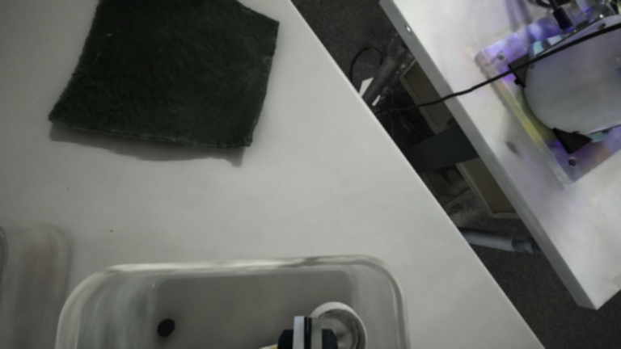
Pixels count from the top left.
Q: Which of the point at x=597, y=121 and the dark green cloth at x=153, y=87 is the camera farther from?
A: the point at x=597, y=121
Q: Which of the point at x=457, y=92 and the point at x=276, y=2 is the camera farther from?
A: the point at x=457, y=92
Q: distance camera the point at x=178, y=8
Use metres.
A: approx. 0.176 metres
Q: I want to know how far the point at x=429, y=292 is from the camera. Use metres.
A: approx. 0.182 metres
Q: Could you tell me how far apart the dark green cloth at x=153, y=87 and the point at x=178, y=8 really are, in metres?
A: approx. 0.063 metres
Q: How far from the point at x=10, y=2 is the point at x=457, y=92, in metres?
A: approx. 0.504 metres
Q: From the viewpoint of this shot, is the point at x=457, y=235 under 0.08 metres away? (yes/no)
A: no
